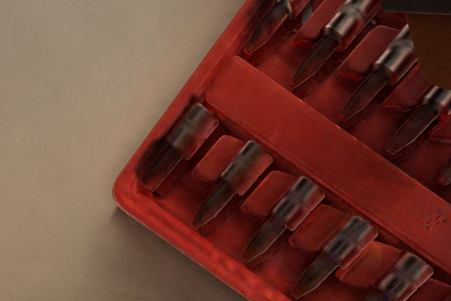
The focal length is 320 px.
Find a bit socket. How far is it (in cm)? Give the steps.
Position in the image: (351, 245)
Endpoints: (293, 296), (366, 221)
Span in the image = sqrt((366 - 293)^2 + (296 - 221)^2) = 105 px
Real span ≈ 3.8 cm
Distance from the camera = focal length * real span / span in the image = 320 * 3.8 / 105 = 11.6 cm
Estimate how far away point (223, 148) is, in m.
0.12
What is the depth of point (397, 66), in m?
0.11
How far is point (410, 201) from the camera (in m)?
0.12
